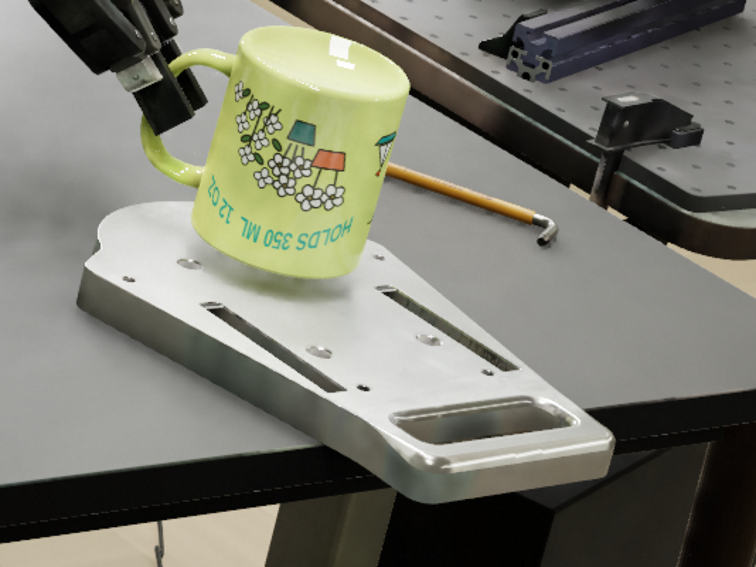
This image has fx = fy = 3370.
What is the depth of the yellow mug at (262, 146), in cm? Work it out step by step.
Physical size ≈ 12.0 cm
Endpoints: (231, 257), (297, 27)
Size in pixels = √((297 − 231)² + (257 − 27)²) = 239 px
Depth = focal length × physical size / size in pixels = 3370 × 12.0 / 239 = 169.2 cm
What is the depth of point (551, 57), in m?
2.08
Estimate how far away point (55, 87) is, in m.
1.89
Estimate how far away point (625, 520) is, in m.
2.57
